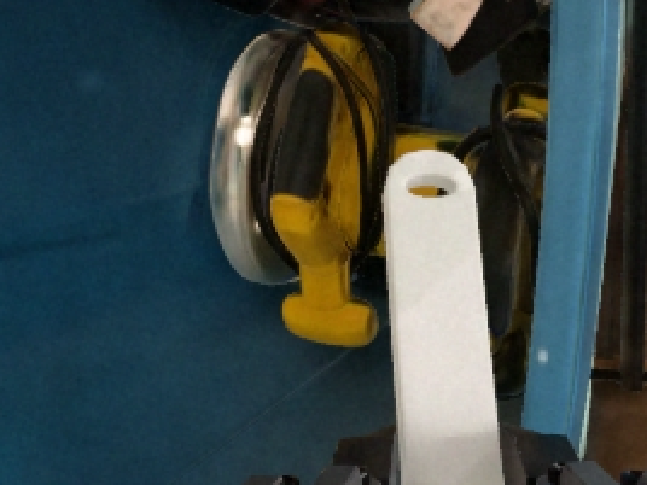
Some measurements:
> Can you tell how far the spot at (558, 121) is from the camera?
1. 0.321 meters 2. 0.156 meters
1
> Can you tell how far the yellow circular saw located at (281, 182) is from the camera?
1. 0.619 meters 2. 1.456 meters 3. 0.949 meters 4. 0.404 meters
1
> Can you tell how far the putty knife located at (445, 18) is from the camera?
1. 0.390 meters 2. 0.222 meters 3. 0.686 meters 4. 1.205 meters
3
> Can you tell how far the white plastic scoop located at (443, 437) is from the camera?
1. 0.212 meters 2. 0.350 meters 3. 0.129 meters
1
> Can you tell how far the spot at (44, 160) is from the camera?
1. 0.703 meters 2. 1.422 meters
1
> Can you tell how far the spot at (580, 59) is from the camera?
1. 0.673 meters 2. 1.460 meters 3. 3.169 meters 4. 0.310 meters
4
